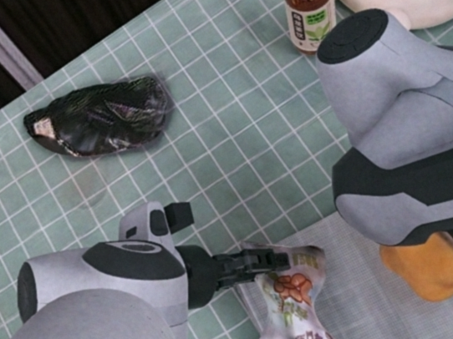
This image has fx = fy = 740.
Q1. Confirm or deny: the black crumpled bag at pixel (118, 103) is wider than 200 mm. Answer yes or no.
A1. no

Q2. What's the overall length of the black crumpled bag at pixel (118, 103), in mm?
A2. roughly 231 mm

Q3. How far does the camera sit from the white snack bag at pixel (292, 328), in mm?
A3. roughly 904 mm

Q4. In the actual world, the white snack bag at pixel (292, 328) is how far from the black crumpled bag at pixel (118, 103), in mm?
A4. roughly 431 mm

